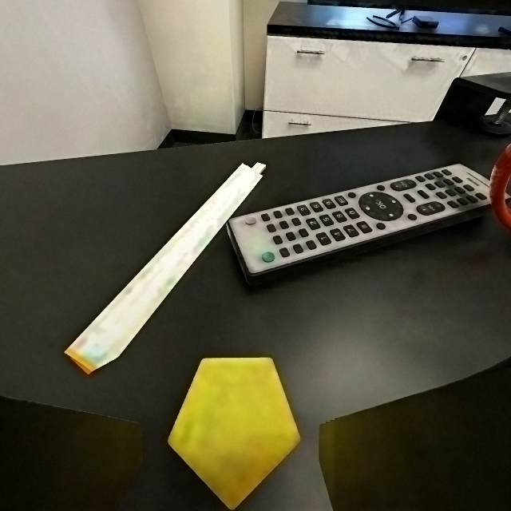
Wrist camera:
<question>My fingers vs the long white strip at (177, 253): how far apart, left to right?</question>
<answer>left: 4.4 centimetres</answer>
<question>Up or down, in the image from the gripper's camera, to point the fingers at the long white strip at (177, 253)?</question>
<answer>up</answer>
<question>From the wrist camera view, how far is pixel (474, 159) from the fingertips?</question>
<answer>approximately 32.2 centimetres</answer>
<question>how far is the silver black remote at (273, 232) in front of gripper along the direction its pointing</question>
<answer>approximately 8.3 centimetres</answer>
<question>What's the left-right separation from the fingertips to the silver black remote at (273, 232)?</question>
<answer>right: 1.9 centimetres</answer>
<question>Is pixel (346, 173) located on the left relative to the gripper in this image? Reply YES or NO.</question>
<answer>NO</answer>
<question>For alignment with pixel (102, 172), would you move the gripper left or right?</question>
<answer>left</answer>
